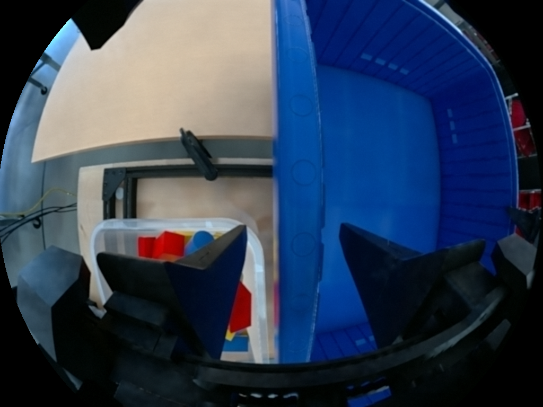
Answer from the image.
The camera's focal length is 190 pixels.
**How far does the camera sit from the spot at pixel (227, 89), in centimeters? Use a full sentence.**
From the viewpoint of this photo, the spot at pixel (227, 89) is 29.8 centimeters away.

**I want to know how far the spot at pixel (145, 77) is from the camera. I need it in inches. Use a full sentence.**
The range from the camera to the spot at pixel (145, 77) is 11.0 inches.

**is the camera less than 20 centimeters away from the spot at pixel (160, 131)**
No

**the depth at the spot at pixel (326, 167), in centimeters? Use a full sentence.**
Seen from the camera, the spot at pixel (326, 167) lies at a depth of 28.3 centimeters.

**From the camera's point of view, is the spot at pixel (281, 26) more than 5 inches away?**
No

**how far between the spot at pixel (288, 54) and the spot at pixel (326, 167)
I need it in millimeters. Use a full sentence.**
The 3D distance between the spot at pixel (288, 54) and the spot at pixel (326, 167) comes to 225 millimeters.

